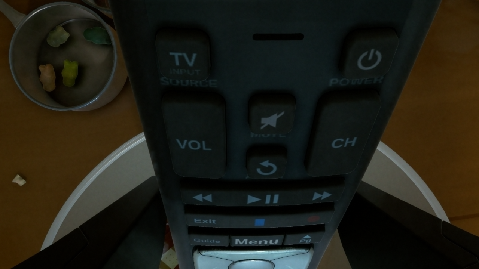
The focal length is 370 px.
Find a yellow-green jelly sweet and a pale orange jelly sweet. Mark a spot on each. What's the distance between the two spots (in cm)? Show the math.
Yellow-green jelly sweet: at (70, 67), depth ≈ 23.1 cm
Pale orange jelly sweet: at (47, 82), depth ≈ 22.9 cm
Offset in the image plane ≈ 1.7 cm
Depth offset = 23.1 - 22.9 = 0.2 cm
Total distance = sqrt(offset in the image plane^2 + depth offset^2) = sqrt(1.7^2 + 0.2^2) = 1.7 cm
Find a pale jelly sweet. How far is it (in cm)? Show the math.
Position in the image: (57, 36)
Edge pixels: (49, 44), (64, 29)
Apparent size = sqrt((64 - 49)^2 + (44 - 29)^2) = 21 px
Real size ≈ 1.3 cm
Depth = focal length * real size / apparent size = 370 * 1.3 / 21 = 22.9 cm
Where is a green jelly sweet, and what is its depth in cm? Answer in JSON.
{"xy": [103, 35], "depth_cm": 22.9}
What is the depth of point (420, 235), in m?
0.07
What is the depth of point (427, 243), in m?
0.07
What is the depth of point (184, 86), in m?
0.06
